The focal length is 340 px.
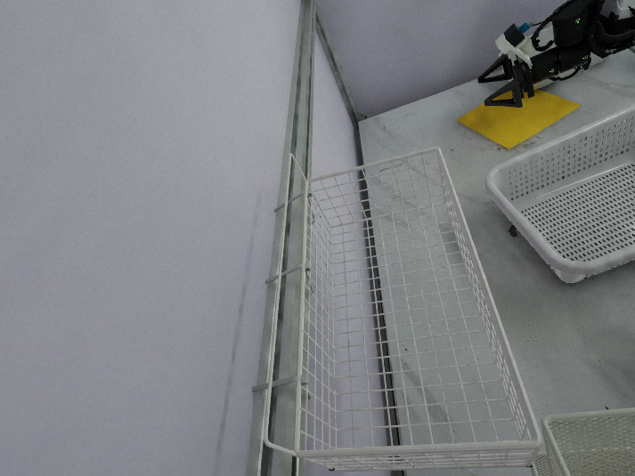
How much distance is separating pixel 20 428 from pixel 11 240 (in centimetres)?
7.2

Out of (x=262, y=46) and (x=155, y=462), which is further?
(x=262, y=46)

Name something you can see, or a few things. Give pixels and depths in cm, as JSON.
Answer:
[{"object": "white wire basket", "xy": [401, 451], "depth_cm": 19.7}]

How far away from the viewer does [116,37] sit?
227 millimetres

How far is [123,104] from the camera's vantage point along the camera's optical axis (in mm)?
218

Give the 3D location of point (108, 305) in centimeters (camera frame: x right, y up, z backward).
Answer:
(-10.4, -3.4, -17.3)

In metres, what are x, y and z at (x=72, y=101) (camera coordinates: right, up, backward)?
(-0.129, 0.072, -0.185)

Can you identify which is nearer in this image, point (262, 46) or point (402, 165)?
point (262, 46)

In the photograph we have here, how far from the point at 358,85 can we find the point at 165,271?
1.082 metres

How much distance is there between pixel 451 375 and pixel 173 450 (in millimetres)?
508

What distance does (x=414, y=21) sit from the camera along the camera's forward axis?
989mm

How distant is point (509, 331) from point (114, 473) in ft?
1.967

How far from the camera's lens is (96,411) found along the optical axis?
0.154 meters

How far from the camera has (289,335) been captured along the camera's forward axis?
0.931 ft

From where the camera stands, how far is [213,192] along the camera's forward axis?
0.935 ft

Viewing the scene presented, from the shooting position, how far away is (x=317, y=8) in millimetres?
941

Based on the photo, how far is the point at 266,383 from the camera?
26.6 cm

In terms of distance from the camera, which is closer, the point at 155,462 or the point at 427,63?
the point at 155,462
